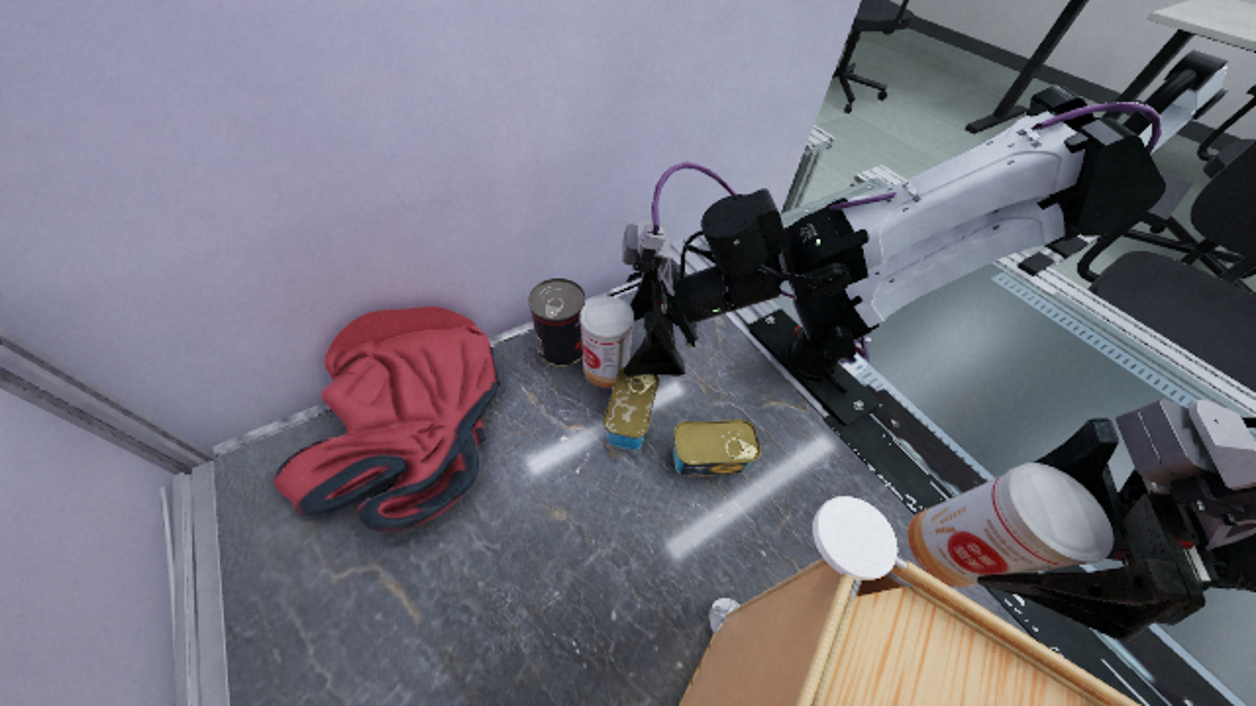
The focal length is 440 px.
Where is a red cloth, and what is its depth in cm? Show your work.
Position in the image: (438, 399)
Edges: (359, 515), (446, 310)
Span in the image = sqrt((446 - 359)^2 + (515 - 310)^2) = 223 px
Actual span ≈ 27.8 cm
Distance = focal length * actual span / span in the image = 440 * 27.8 / 223 = 54.9 cm
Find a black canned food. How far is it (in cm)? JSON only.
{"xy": [554, 322], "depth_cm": 56.2}
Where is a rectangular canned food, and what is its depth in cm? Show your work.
Position in the image: (636, 416)
Edges: (620, 446), (637, 374)
Span in the image = sqrt((637 - 620)^2 + (446 - 374)^2) = 74 px
Actual span ≈ 9.4 cm
Distance = focal length * actual span / span in the image = 440 * 9.4 / 74 = 55.9 cm
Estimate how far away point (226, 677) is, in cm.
42.1
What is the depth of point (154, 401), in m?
0.505
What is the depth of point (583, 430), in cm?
57.9
